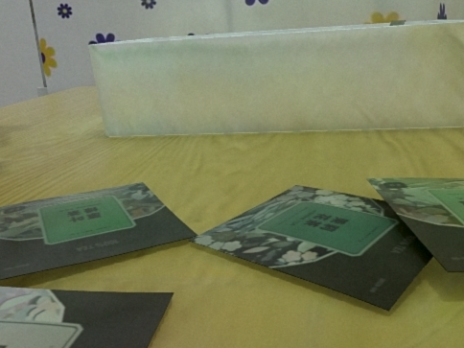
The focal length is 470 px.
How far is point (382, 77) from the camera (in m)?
0.361
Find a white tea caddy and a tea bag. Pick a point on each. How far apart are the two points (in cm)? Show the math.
White tea caddy: pixel (428, 62), depth: about 35.3 cm
Tea bag: pixel (318, 251), depth: about 17.4 cm
Difference in the image plane: about 14.9 cm
Depth difference = 35.3 - 17.4 = 17.9 cm
Distance = sqrt(difference in the image plane^2 + depth difference^2) = sqrt(14.9^2 + 17.9^2) = 23.3 cm
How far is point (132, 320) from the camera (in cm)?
14.4
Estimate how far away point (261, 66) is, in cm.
37.3
